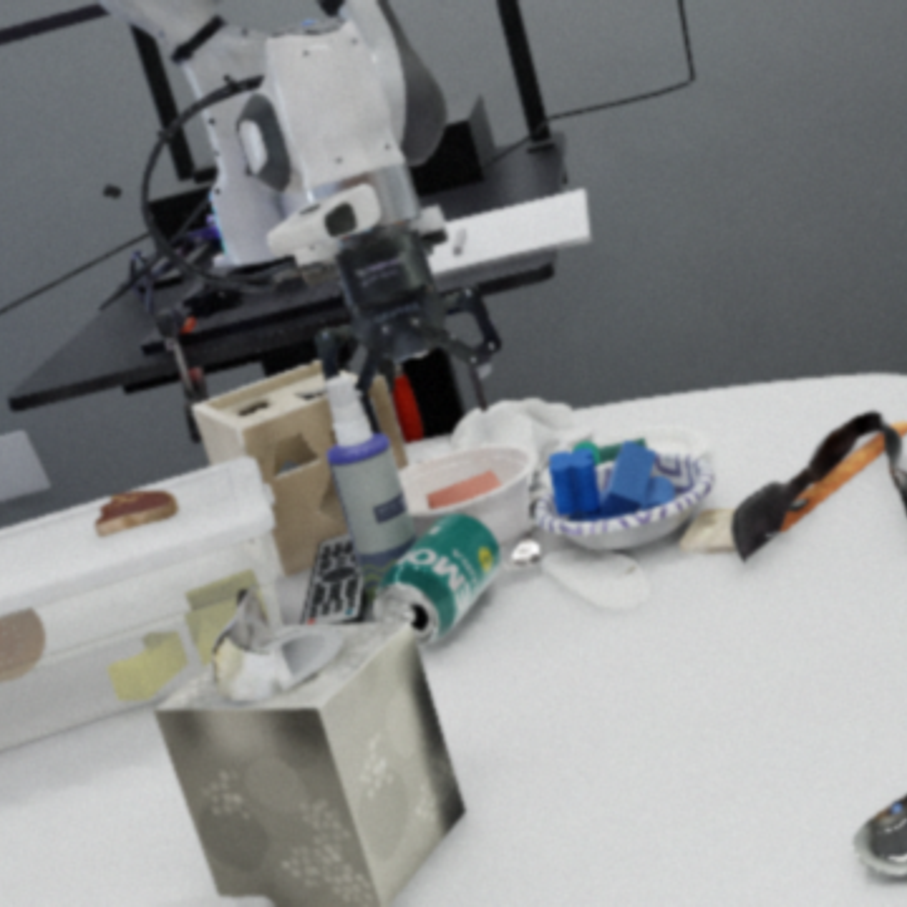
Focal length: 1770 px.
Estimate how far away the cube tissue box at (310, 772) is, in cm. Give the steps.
Real size ≈ 15.3 cm
Endpoints: (188, 808), (443, 733)
Size in pixels = √((443 - 188)² + (808 - 733)²) = 266 px
Distance from the camera = focal length · real size / size in pixels = 1770 · 15.3 / 266 = 101.8 cm
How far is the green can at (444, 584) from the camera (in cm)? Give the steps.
Real size ≈ 6.5 cm
Endpoints: (406, 552), (470, 606)
Size in pixels = √((470 - 406)² + (606 - 552)²) = 84 px
Distance from the camera = focal length · real size / size in pixels = 1770 · 6.5 / 84 = 137.0 cm
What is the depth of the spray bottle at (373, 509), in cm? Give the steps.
Real size ≈ 4.9 cm
Endpoints: (345, 518), (405, 501)
Size in pixels = √((405 - 345)² + (518 - 501)²) = 62 px
Distance from the camera = focal length · real size / size in pixels = 1770 · 4.9 / 62 = 139.9 cm
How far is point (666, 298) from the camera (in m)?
3.34
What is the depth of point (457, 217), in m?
2.24
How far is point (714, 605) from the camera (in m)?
1.28
